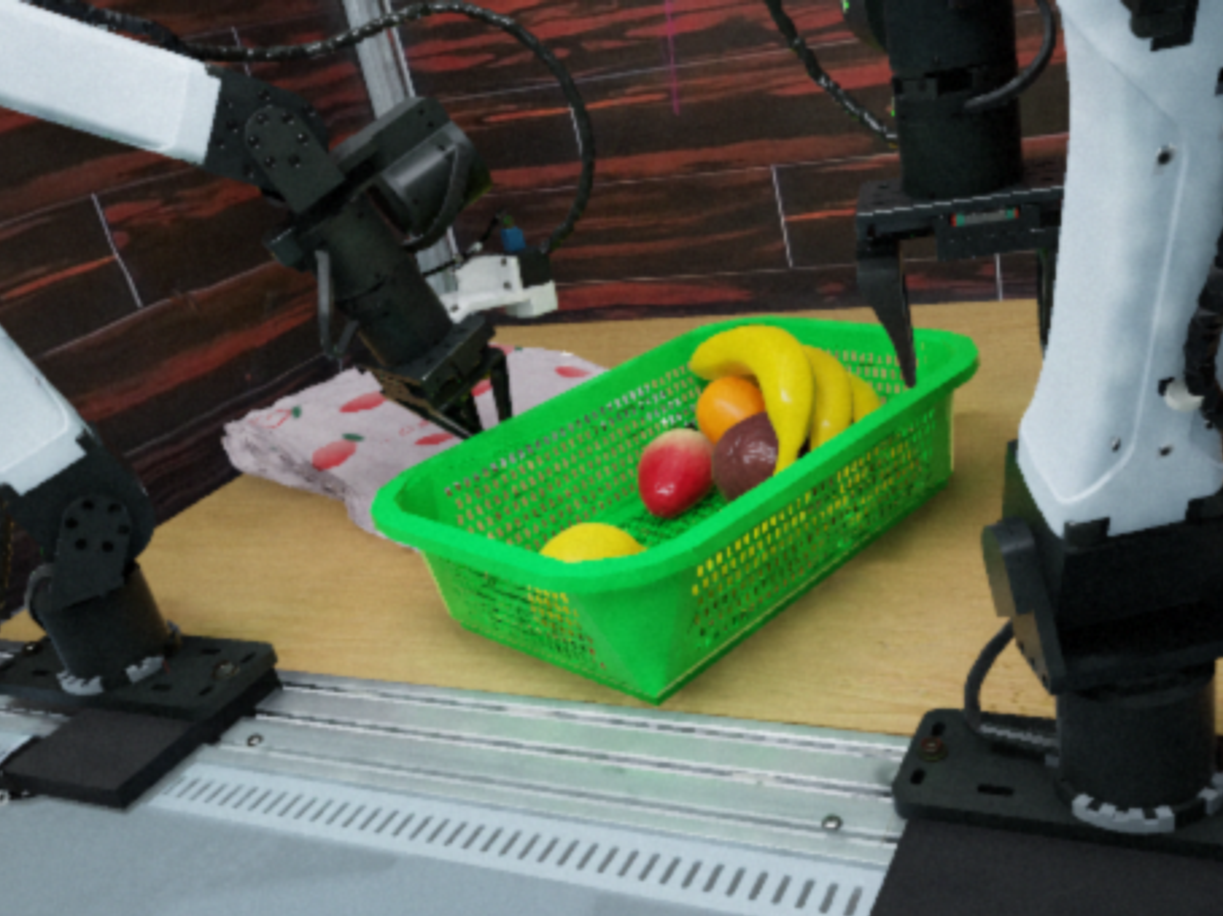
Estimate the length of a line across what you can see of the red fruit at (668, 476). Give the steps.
Physical size ≈ 6.7 cm
Edges: (644, 502), (706, 439)
Size in pixels = sqrt((706 - 644)^2 + (502 - 439)^2) = 88 px
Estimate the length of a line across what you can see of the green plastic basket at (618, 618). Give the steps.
Physical size ≈ 36.5 cm
Edges: (460, 622), (977, 369)
Size in pixels = sqrt((977 - 460)^2 + (622 - 369)^2) = 576 px
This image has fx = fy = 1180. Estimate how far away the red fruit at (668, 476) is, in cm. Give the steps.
Distance = focal length * physical size / size in pixels = 1180 * 6.7 / 88 = 89.8 cm
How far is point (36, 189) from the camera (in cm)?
100.8
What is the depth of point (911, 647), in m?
0.665
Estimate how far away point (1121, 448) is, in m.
0.397
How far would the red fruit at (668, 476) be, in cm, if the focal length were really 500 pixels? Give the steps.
Distance = focal length * physical size / size in pixels = 500 * 6.7 / 88 = 38.1 cm
